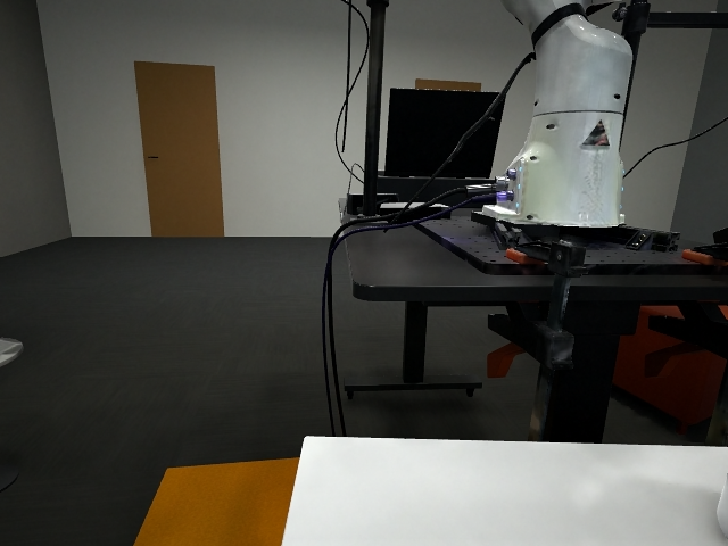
Looking at this photo, is the surface at 455,217 farther from the camera than the surface at 495,447?

Yes

Depth to the surface at 225,504, please.

Maybe 113.6 cm.

Quick check: how far is the surface at 448,185 from the surface at 495,447?

I'd say 100.0 cm.

The surface at 120,540 closer than the surface at 289,485?

Yes

Quick sanity check: the surface at 610,454 more than 60 cm out from the camera?

No

How far away does the surface at 448,185 sit from the point where this was shot?

I'd say 120.1 cm.

